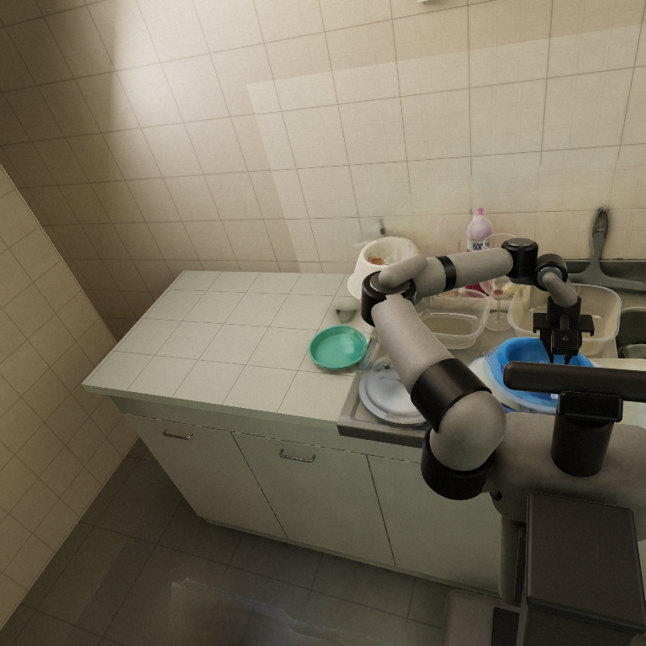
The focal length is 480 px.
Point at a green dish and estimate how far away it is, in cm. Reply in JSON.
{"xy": [329, 353], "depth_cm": 128.6}
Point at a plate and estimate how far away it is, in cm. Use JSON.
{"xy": [529, 405], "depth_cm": 94.6}
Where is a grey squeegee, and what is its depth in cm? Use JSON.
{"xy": [589, 277], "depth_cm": 126.0}
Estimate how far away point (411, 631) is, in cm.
156.5
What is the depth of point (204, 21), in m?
1.183
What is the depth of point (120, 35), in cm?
127.9
